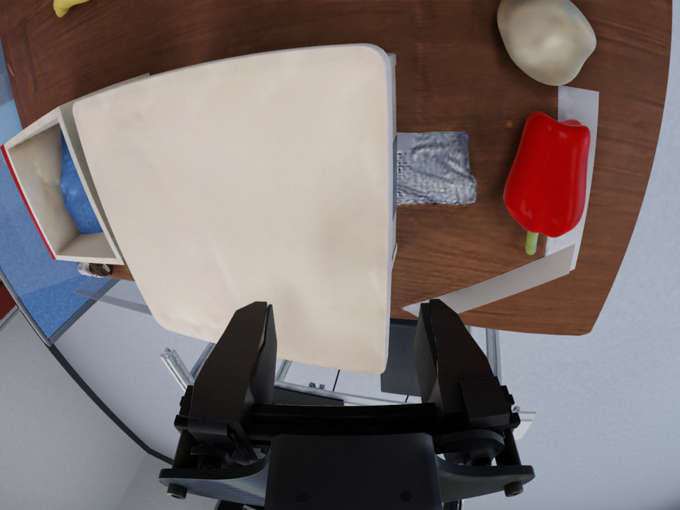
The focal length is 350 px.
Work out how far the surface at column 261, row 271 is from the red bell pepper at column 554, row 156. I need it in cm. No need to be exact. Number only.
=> 15
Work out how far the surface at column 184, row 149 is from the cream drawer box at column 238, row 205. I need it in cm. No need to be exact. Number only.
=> 3
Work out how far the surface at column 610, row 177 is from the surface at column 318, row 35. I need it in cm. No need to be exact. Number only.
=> 20
